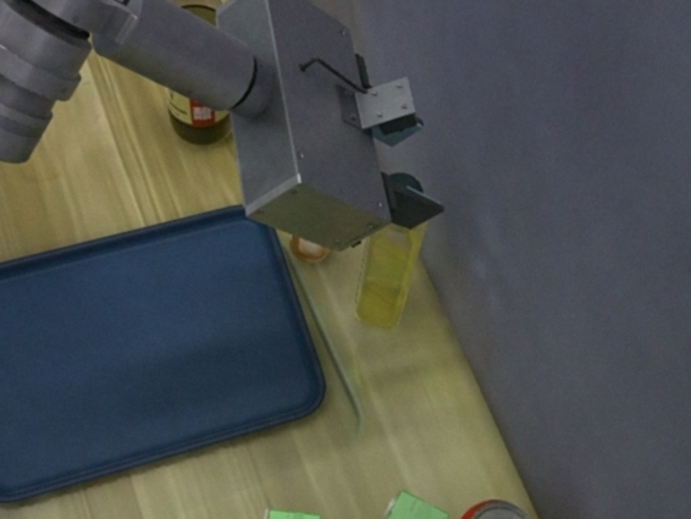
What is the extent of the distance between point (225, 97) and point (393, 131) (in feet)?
0.404

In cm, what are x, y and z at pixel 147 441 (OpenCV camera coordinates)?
(-16.6, 15.2, 82.1)

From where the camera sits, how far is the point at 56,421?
2.702 feet

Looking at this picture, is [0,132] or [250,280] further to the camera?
[250,280]

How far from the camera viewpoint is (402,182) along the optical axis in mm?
723

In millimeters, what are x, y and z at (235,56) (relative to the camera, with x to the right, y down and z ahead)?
(-61, -111, 549)

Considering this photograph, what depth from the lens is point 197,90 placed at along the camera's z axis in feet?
1.791

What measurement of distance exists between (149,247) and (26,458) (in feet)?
0.710

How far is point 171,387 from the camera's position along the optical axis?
0.844m

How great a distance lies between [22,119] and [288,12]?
0.193 metres

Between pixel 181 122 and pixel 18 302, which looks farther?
pixel 181 122

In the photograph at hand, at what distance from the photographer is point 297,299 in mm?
880

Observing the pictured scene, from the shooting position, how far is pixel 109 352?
855mm

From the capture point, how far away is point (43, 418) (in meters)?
0.824

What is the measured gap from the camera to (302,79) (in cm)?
59.1

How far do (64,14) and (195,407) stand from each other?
438mm

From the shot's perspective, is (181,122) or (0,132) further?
(181,122)

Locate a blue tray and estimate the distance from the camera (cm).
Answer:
[192, 310], 87.8 cm
